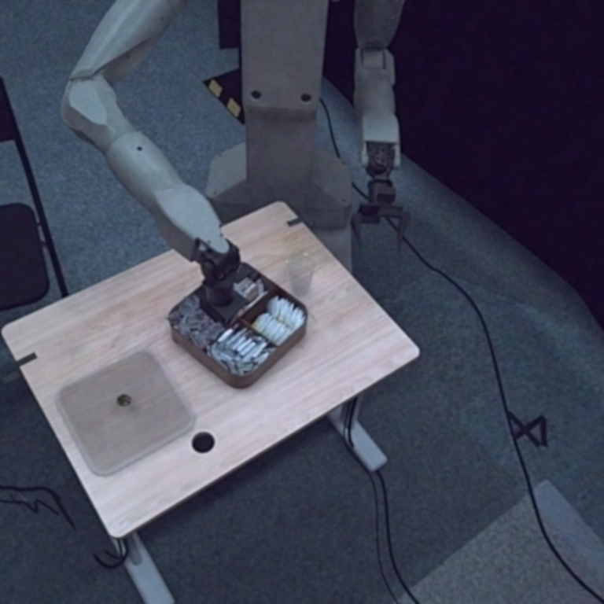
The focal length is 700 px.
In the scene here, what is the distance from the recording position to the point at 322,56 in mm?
1595

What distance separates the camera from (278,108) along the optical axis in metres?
1.716

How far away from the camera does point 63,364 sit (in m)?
1.600

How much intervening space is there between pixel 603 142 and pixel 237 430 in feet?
4.943

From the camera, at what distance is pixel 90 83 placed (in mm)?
1430

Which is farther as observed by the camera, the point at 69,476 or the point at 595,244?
the point at 595,244

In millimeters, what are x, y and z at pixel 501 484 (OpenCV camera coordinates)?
(608, 557, 2136)

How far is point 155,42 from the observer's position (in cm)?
151.8

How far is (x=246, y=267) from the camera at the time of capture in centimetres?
149.9

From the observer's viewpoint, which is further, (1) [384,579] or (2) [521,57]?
(2) [521,57]

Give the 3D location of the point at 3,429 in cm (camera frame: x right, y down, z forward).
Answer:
(-91.8, 39.3, 215.6)

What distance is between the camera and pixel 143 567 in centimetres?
189.8

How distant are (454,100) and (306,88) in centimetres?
113.5

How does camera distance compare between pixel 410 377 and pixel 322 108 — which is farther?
pixel 322 108

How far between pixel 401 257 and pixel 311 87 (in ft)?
3.650

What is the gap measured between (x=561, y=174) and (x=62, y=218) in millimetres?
1843

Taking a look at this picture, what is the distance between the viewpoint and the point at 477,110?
8.433ft
